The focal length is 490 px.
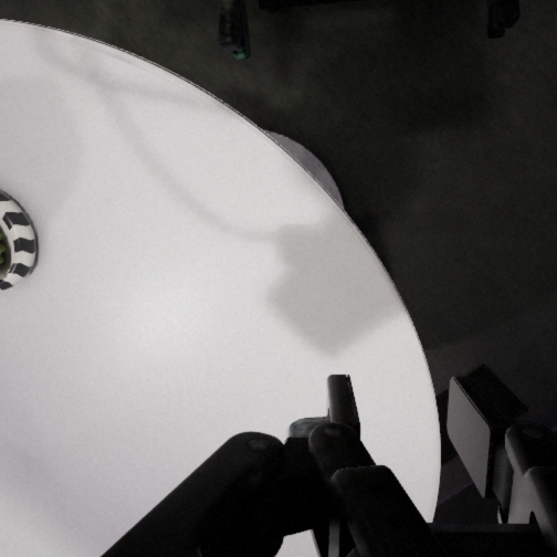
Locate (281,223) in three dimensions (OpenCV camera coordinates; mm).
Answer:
(3, -50, 443)

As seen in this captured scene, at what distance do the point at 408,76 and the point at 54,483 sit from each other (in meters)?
1.268

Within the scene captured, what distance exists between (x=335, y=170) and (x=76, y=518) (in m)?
1.135

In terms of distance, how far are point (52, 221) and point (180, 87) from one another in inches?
7.24

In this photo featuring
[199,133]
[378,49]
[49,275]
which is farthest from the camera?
[378,49]

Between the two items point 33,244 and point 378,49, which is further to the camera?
point 378,49

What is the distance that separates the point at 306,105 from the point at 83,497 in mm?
1168

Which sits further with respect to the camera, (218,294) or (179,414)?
(179,414)

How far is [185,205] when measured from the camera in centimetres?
45.4

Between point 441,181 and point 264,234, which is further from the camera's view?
point 441,181

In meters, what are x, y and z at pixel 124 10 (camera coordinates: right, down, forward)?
(-0.441, -0.771, 1.432)

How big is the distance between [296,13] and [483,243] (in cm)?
85.9

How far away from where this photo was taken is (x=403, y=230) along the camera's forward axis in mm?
1492

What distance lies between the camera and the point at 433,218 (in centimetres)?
146.3

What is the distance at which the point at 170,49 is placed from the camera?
144.3 cm

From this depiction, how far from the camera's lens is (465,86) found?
1.326 m

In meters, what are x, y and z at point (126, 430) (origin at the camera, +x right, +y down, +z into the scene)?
(-0.170, 0.170, 0.559)

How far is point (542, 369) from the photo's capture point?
1561mm

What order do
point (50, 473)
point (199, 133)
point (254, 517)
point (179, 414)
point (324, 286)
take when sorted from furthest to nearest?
point (50, 473), point (179, 414), point (324, 286), point (199, 133), point (254, 517)

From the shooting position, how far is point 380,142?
4.653 ft

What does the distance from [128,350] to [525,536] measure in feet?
1.575

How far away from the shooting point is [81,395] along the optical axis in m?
0.553

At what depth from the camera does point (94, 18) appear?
145.5 cm
